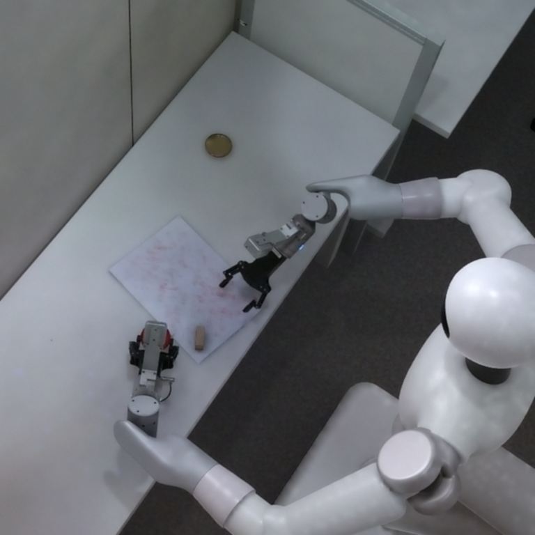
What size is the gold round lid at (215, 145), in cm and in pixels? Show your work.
Physical size ≈ 6.7 cm
Edge pixels: (204, 145), (232, 145)
Size in the image = 232 − 204 = 28 px
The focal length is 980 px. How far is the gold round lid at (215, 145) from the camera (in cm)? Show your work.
Distance = focal length × physical size ÷ size in the image = 980 × 6.7 ÷ 28 = 234.5 cm
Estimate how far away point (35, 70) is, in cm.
171.1
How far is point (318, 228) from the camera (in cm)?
229.0
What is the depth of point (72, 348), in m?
2.096
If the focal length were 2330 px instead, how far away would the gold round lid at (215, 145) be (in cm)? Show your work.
Distance = focal length × physical size ÷ size in the image = 2330 × 6.7 ÷ 28 = 557.5 cm
